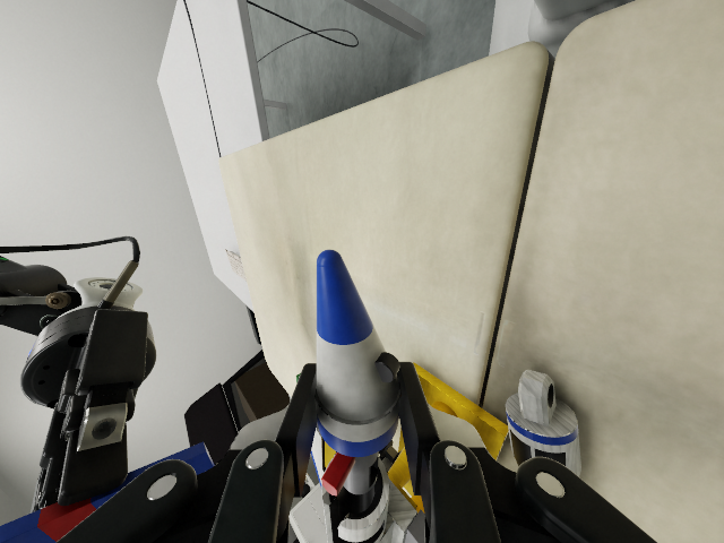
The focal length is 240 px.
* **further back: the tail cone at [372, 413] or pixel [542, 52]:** pixel [542, 52]
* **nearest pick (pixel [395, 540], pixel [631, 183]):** pixel [631, 183]
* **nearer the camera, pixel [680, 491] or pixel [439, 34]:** pixel [680, 491]
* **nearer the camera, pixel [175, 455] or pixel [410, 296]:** pixel [175, 455]
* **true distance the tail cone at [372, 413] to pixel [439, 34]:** 1.34 m
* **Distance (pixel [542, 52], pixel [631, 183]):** 0.08 m
